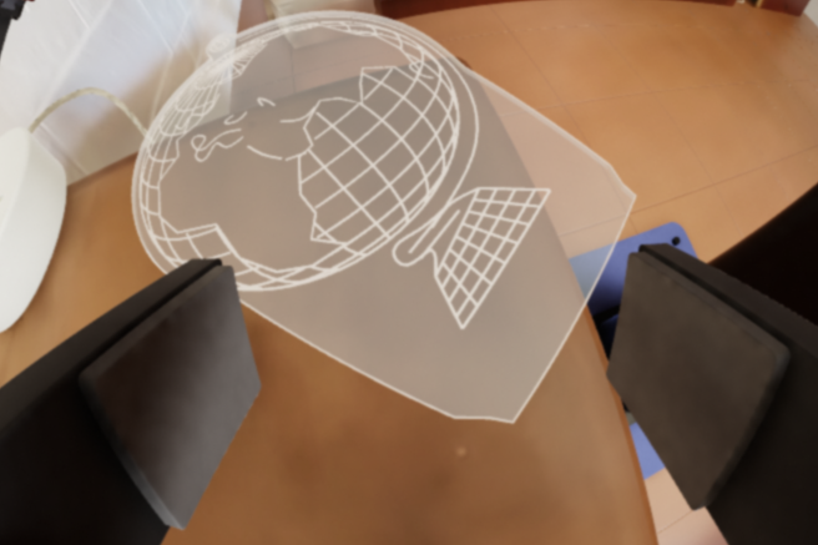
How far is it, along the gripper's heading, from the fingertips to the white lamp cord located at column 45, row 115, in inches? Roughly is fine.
4 inches
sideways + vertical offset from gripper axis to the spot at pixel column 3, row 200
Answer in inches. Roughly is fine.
7 inches to the left, 1 inch up
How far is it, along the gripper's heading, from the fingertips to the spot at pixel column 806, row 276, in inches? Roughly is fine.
4 inches
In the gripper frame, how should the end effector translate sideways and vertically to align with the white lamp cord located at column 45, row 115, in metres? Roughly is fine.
0.24 metres to the left, 0.07 metres up
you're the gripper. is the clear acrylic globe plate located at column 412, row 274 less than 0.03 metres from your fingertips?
no
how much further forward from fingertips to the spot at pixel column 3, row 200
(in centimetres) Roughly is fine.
3 centimetres
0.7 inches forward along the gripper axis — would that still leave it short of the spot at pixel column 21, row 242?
yes
